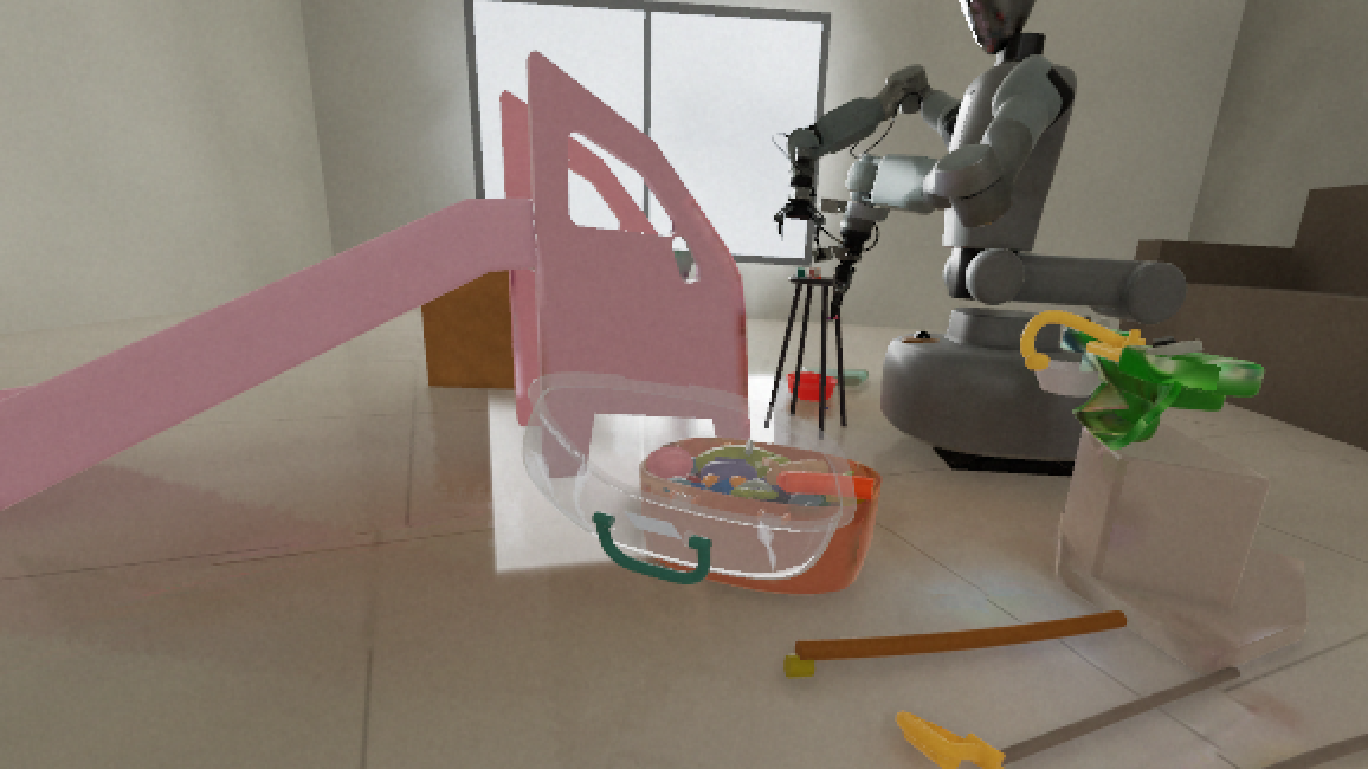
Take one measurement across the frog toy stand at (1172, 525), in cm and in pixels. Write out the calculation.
Physical span ≈ 44.9 cm
Edge pixels: (1143, 338), (1195, 671)
Span in pixels = √((1195 - 1143)² + (671 - 338)²) = 337 px
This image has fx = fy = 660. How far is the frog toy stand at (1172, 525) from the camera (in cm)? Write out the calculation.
Depth = focal length · physical span / span in pixels = 660 · 44.9 / 337 = 87.9 cm
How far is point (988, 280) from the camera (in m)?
1.45
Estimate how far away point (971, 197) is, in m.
1.06
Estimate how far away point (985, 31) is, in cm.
138.9
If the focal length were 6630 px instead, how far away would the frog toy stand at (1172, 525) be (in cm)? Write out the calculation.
Depth = focal length · physical span / span in pixels = 6630 · 44.9 / 337 = 883.3 cm
